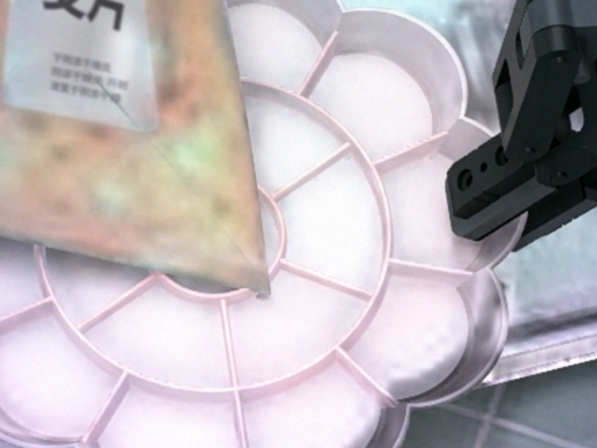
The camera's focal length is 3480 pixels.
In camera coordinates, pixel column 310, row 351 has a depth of 97.1cm.
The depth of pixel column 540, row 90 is 90.7cm.
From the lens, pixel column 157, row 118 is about 98.1cm away.
